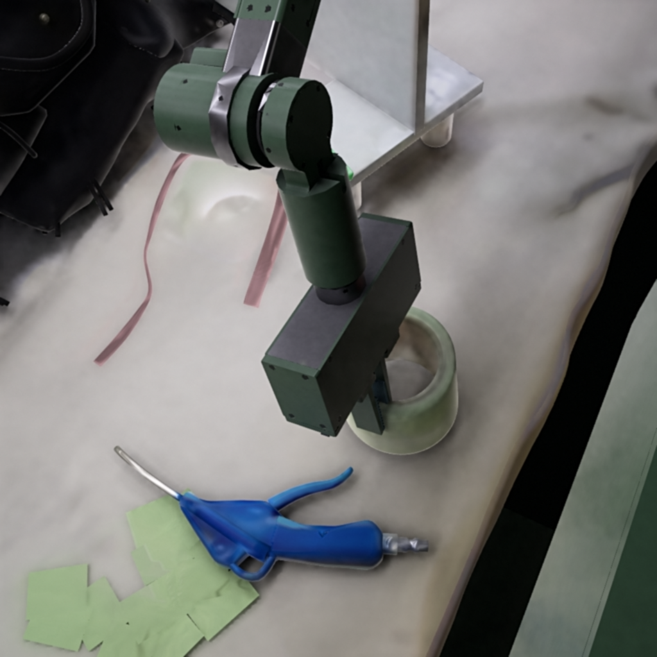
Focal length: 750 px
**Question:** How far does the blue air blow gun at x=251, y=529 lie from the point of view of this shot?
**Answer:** Its depth is about 633mm.

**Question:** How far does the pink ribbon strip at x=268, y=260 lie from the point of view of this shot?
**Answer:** Its depth is about 788mm.

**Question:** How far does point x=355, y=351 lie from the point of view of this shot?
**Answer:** Its depth is about 521mm.

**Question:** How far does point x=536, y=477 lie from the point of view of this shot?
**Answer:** Its depth is about 1428mm.

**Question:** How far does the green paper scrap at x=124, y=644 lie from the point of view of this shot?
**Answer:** Its depth is about 611mm.

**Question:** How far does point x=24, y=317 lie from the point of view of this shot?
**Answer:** Its depth is about 785mm.

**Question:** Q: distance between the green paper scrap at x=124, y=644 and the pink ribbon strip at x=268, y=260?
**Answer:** Close to 387mm.

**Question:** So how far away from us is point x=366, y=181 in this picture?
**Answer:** 856mm or so.

